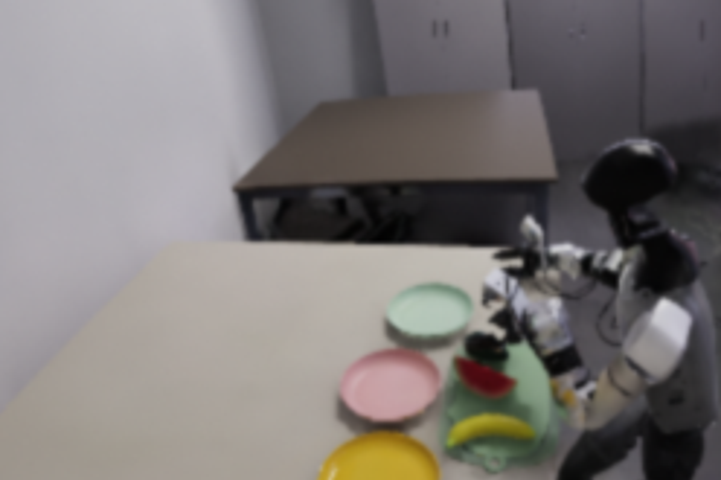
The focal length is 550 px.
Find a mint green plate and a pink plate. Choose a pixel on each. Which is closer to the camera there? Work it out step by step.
Mint green plate: pixel (425, 321), depth ≈ 118.1 cm
Pink plate: pixel (411, 379), depth ≈ 103.6 cm
Comparison: 103.6 < 118.1
Answer: pink plate
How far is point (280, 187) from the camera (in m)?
2.086
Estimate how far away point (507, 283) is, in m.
0.873
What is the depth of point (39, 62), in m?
1.236
